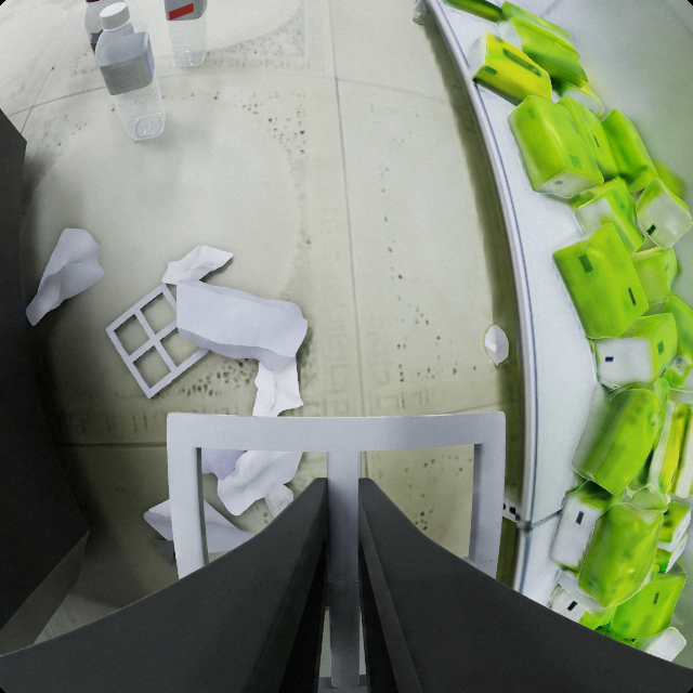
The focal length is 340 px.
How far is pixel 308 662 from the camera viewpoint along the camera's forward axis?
4.1 cm

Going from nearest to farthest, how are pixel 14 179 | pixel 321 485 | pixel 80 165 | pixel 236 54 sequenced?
pixel 321 485, pixel 14 179, pixel 80 165, pixel 236 54

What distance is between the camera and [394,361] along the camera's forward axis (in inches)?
15.36

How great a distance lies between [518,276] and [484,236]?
15.5 centimetres

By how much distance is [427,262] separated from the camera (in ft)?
1.35

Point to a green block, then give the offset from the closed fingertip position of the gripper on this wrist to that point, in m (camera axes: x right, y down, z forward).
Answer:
(611, 574), offset (0.262, 0.188, 0.126)

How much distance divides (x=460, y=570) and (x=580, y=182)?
42.2 centimetres

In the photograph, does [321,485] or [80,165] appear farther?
[80,165]

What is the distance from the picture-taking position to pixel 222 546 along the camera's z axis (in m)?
0.32

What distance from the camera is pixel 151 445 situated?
31.0 cm

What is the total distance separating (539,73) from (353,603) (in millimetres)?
562

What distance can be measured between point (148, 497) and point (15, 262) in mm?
303

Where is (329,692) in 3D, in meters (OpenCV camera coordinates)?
(-0.005, 0.101, 0.060)

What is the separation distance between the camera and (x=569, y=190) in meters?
0.31

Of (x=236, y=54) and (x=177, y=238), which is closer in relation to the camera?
(x=177, y=238)

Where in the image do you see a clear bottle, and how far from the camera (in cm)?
(133, 64), 19.6 cm

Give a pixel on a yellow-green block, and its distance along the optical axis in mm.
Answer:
(485, 56), 287 mm

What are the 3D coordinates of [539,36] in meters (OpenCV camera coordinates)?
(0.313, -0.503, 0.309)

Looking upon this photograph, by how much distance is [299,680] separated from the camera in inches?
1.50

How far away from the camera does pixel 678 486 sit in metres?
0.24
